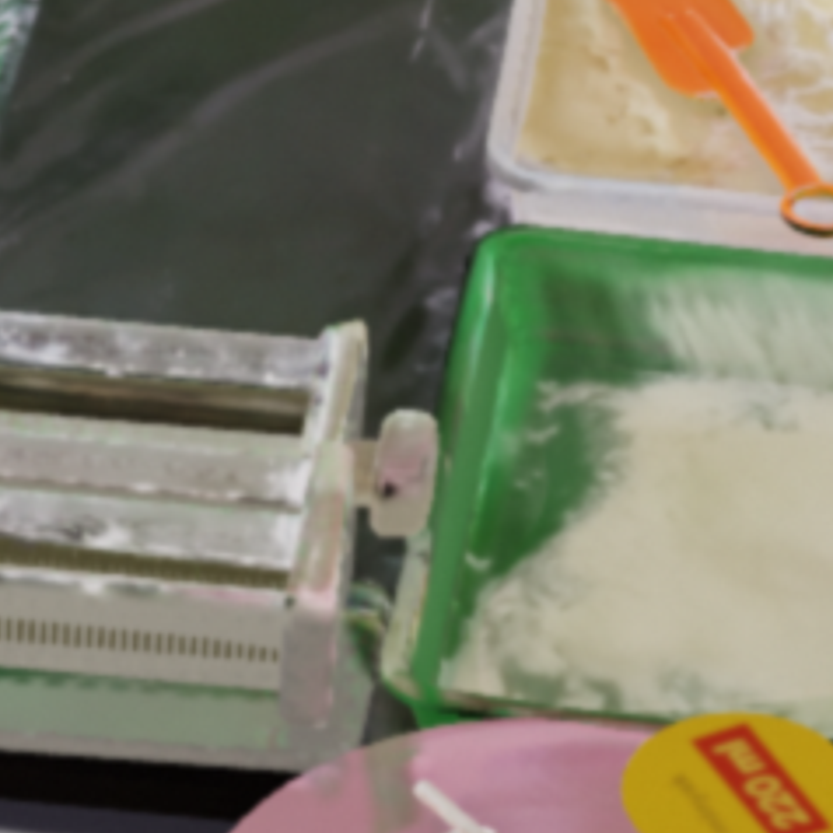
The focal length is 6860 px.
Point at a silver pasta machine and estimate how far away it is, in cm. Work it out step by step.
Location: (208, 593)
Edge pixels: (56, 804), (98, 318)
Size in the image = √((98 - 56)² + (804 - 318)²) = 488 px
Physical size ≈ 15.9 cm
Depth = focal length · physical size / size in the image = 6860 · 15.9 / 488 = 223.5 cm
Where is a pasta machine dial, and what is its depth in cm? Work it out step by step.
Location: (400, 456)
Edge pixels: (392, 413), (392, 534)
Size in the image = 534 - 413 = 121 px
Physical size ≈ 3.9 cm
Depth = focal length · physical size / size in the image = 6860 · 3.9 / 121 = 221.1 cm
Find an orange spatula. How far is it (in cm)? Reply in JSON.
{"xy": [691, 50], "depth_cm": 250.6}
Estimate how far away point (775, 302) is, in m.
2.40
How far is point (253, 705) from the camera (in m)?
2.24
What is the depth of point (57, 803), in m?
2.23
